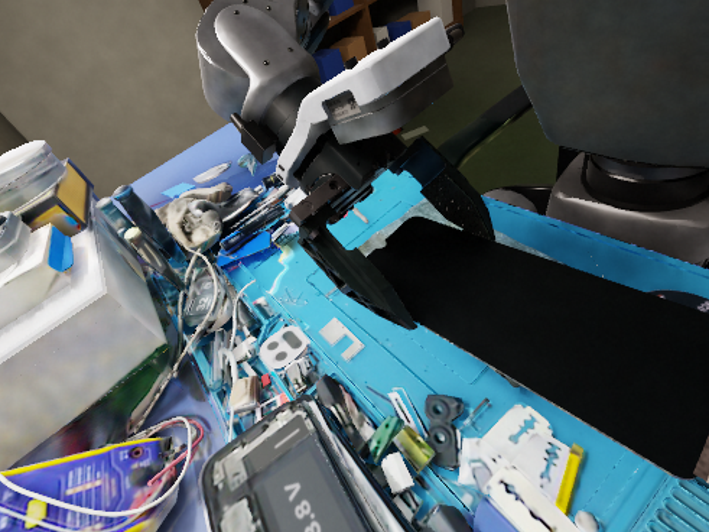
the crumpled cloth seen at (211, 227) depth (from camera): 0.381 m
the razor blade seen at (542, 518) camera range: 0.191 m
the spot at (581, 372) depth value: 0.160 m
